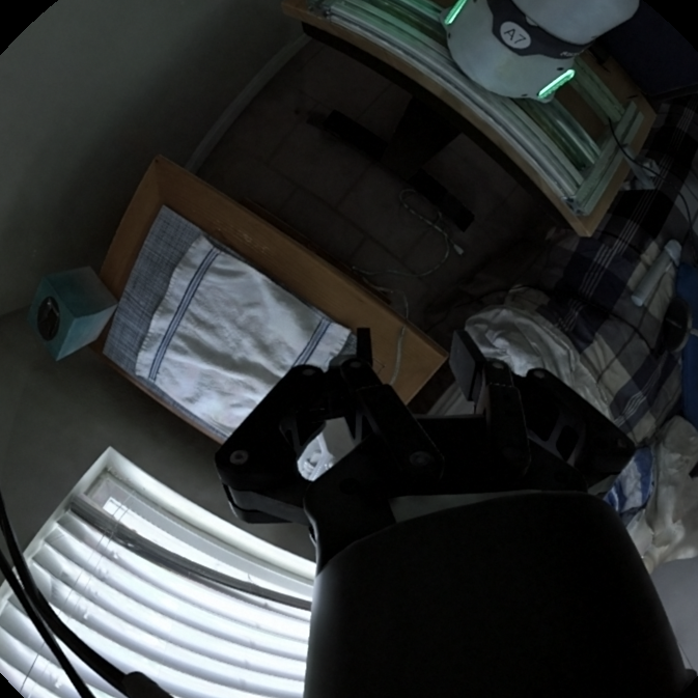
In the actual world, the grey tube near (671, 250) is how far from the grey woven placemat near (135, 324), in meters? 1.16 m
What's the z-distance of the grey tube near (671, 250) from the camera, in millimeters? 446 mm
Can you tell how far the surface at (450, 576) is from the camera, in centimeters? 3 cm
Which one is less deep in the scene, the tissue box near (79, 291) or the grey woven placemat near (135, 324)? the tissue box
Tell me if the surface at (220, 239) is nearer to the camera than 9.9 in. no
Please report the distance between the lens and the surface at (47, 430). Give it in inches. 15 in
